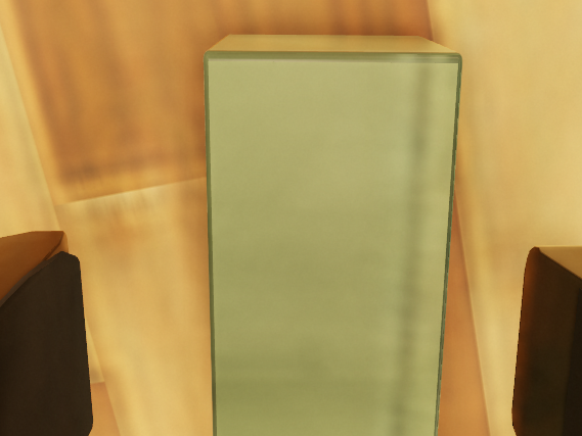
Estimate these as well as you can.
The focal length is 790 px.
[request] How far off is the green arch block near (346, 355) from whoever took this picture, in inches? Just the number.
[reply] 3.8
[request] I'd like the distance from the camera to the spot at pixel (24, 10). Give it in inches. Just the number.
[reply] 4.5
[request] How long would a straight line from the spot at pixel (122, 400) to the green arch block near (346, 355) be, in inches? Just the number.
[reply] 2.0
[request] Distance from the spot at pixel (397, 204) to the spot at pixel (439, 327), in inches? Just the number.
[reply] 0.6
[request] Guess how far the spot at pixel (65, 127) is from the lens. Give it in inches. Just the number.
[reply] 4.7
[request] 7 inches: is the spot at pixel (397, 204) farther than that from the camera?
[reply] no
